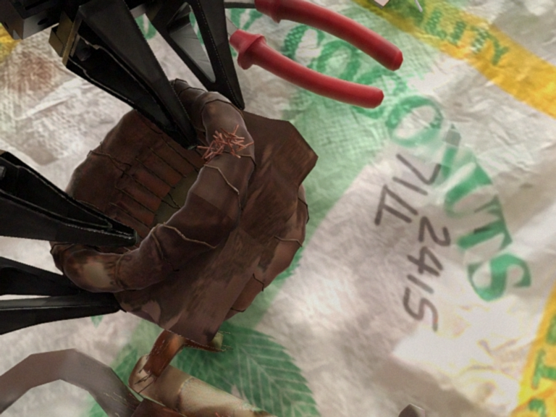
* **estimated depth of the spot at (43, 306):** 8 in.
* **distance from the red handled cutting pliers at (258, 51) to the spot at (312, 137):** 3 in.
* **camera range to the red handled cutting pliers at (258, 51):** 14 in.
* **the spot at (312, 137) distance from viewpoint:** 14 in.
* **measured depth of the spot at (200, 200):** 8 in.
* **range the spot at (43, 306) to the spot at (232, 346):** 6 in.
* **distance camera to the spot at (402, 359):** 13 in.
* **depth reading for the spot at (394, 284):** 14 in.
